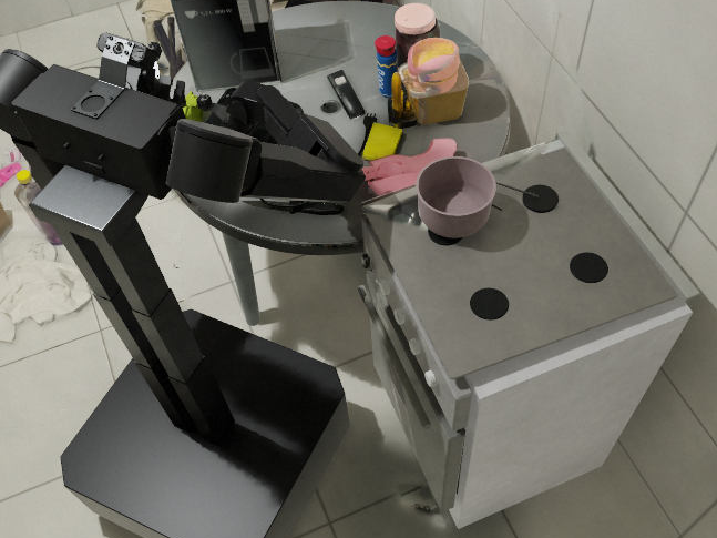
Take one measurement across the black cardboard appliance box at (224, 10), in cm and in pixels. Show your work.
Real span ≈ 23.4 cm
Edge pixels: (175, 17), (270, 4)
Span in pixels = √((270 − 175)² + (17 − 4)²) = 96 px
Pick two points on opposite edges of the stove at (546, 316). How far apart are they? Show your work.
Real span ≈ 55.4 cm
Edge pixels: (418, 362), (680, 269)
Span in pixels = √((680 − 418)² + (362 − 269)²) = 278 px
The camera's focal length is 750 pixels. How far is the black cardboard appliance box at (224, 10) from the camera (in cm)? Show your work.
Distance = focal length × real span ÷ span in pixels = 750 × 23.4 ÷ 96 = 182.8 cm
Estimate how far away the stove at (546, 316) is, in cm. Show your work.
Distance = focal length × real span ÷ span in pixels = 750 × 55.4 ÷ 278 = 149.5 cm
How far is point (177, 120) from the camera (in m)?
1.220
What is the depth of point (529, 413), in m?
1.551
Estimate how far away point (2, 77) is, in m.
1.264
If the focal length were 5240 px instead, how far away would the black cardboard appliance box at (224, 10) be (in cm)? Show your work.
Distance = focal length × real span ÷ span in pixels = 5240 × 23.4 ÷ 96 = 1277.2 cm
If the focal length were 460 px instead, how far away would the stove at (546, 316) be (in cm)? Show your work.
Distance = focal length × real span ÷ span in pixels = 460 × 55.4 ÷ 278 = 91.7 cm
